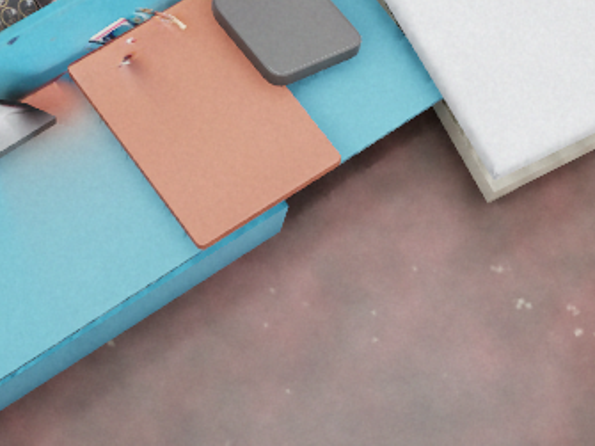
Query: Can you estimate how wide the orange rectangular plate at (253, 132) actually is? In metres, please.
Result: It's about 0.061 meters across.
Query: Can you measure the orange rectangular plate at (253, 132) to the dark grey slab at (265, 0)? In metres, please.
Result: approx 0.056 meters
Query: Tell me the distance between the camera and the orange rectangular plate at (253, 132). In metres, please.
Result: Close to 0.783 meters.
